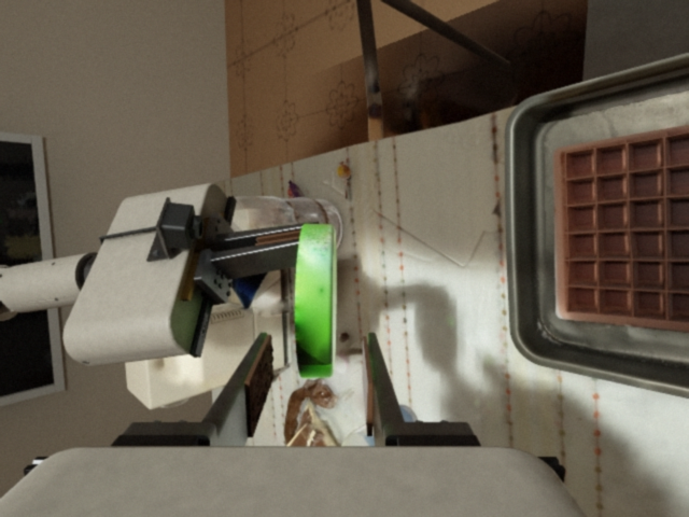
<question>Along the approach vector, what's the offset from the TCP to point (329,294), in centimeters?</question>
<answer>1.4</answer>
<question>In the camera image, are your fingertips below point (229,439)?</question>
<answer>nope</answer>
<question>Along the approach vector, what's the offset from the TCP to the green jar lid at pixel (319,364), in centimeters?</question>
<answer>1.7</answer>
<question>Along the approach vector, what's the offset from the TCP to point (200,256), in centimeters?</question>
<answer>8.9</answer>
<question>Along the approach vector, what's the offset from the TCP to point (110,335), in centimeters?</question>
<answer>5.6</answer>
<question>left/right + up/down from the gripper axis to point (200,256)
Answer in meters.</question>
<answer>0.091 to the left, 0.034 up</answer>
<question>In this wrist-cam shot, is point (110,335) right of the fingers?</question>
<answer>nope</answer>
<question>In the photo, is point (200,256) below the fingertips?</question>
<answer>nope</answer>
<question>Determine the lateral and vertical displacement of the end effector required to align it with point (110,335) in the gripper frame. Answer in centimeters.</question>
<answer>14.3 to the left, 1.3 down</answer>
